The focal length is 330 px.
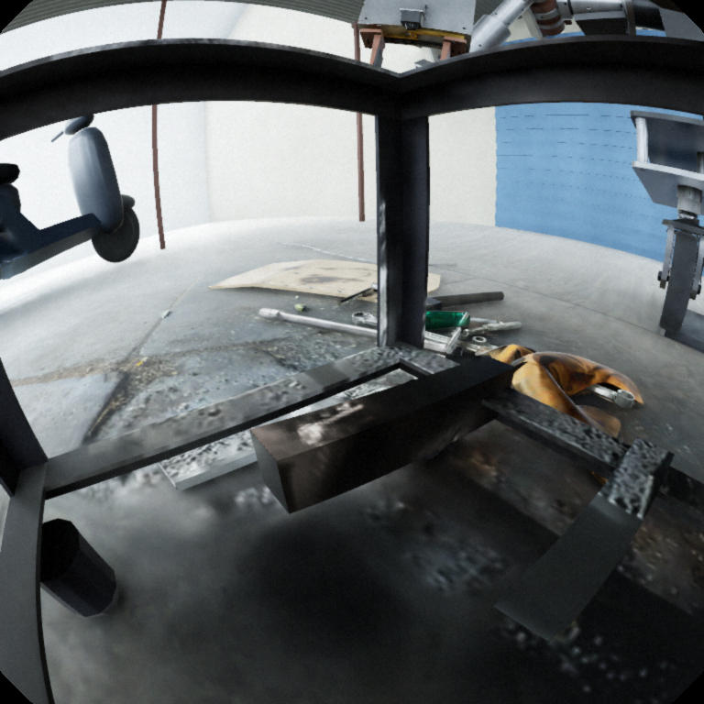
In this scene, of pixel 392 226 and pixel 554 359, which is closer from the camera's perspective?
pixel 392 226

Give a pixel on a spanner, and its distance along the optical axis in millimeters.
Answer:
[627, 398], 248 millimeters

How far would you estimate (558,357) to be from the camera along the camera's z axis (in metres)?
0.295

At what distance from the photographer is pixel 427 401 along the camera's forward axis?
0.470 feet

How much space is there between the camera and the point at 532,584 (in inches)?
2.51

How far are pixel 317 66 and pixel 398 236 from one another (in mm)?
116

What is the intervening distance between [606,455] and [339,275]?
66.8cm

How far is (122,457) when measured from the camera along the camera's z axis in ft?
0.398

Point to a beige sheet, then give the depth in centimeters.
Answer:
(343, 283), 65.9 centimeters

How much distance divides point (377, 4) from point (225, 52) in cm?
37.0

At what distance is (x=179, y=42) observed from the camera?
7.4 centimetres

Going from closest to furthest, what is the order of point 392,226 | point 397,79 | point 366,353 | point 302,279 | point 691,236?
point 397,79 < point 392,226 < point 366,353 < point 691,236 < point 302,279

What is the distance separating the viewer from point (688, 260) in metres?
0.306

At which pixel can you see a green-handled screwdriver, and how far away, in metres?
[434,317], 0.429 metres

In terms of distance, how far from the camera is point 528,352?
0.343 meters

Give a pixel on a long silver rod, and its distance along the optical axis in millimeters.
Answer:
[363, 331], 422 millimeters

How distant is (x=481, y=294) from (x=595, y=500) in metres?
0.512

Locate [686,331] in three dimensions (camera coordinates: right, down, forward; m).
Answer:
(0.640, -0.040, 0.392)

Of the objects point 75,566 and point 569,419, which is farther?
point 569,419

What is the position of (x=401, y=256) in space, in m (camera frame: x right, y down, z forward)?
(0.032, -0.063, 0.208)

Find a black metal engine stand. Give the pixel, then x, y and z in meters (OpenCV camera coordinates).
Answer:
[528,72], at (0.083, -0.132, 0.098)

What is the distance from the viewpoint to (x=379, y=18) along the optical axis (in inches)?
10.14
